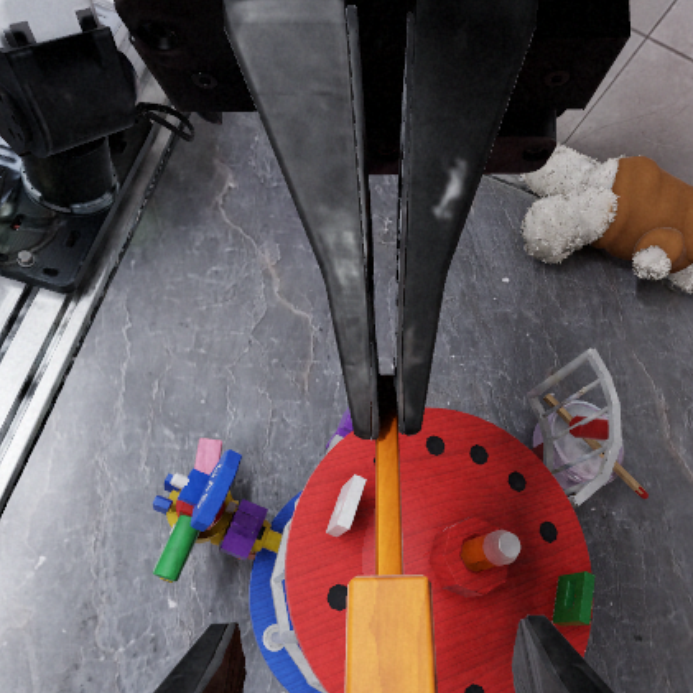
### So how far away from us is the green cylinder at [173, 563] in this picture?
From the lens, the green cylinder at [173, 563] is about 29.2 centimeters away.

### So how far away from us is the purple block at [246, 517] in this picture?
From the lens, the purple block at [246, 517] is about 32.7 centimeters away.

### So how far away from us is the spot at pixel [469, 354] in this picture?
From the lens, the spot at pixel [469, 354] is about 56.0 centimeters away.

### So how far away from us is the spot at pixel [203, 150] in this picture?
From the lens, the spot at pixel [203, 150] is about 59.3 centimeters away.

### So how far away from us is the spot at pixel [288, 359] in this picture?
From the lens, the spot at pixel [288, 359] is about 50.3 centimeters away.

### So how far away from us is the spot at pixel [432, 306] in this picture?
From the lens, the spot at pixel [432, 306] is about 10.6 centimeters away.

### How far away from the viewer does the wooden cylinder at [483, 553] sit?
The estimated depth of the wooden cylinder at [483, 553] from the camera is 21.9 centimeters.

